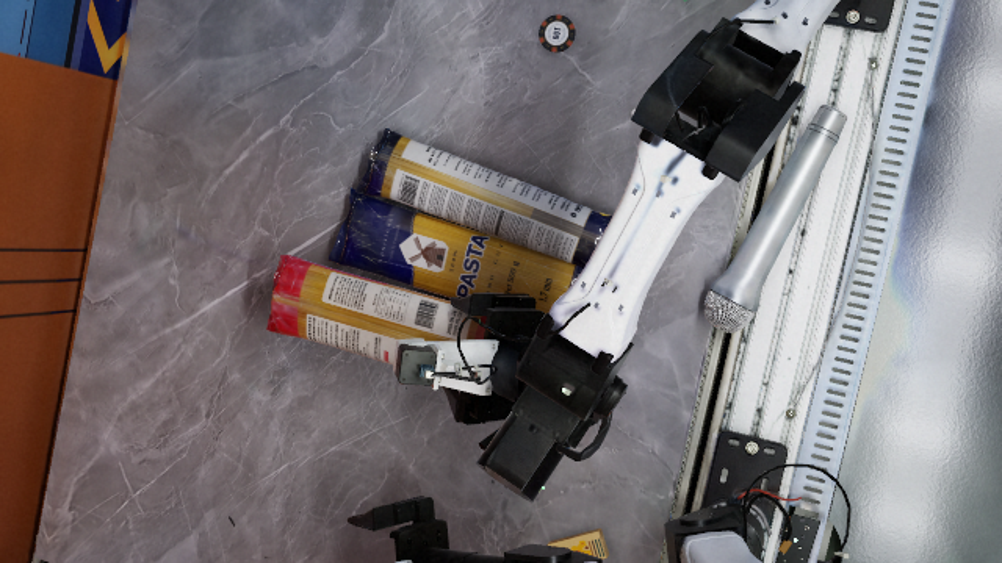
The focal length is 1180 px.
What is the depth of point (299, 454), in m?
1.301
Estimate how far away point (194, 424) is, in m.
1.333
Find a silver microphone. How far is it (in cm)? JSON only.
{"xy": [741, 297], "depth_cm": 113.0}
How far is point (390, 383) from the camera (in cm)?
127.2
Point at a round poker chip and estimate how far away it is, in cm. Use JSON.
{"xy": [555, 30], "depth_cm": 121.3}
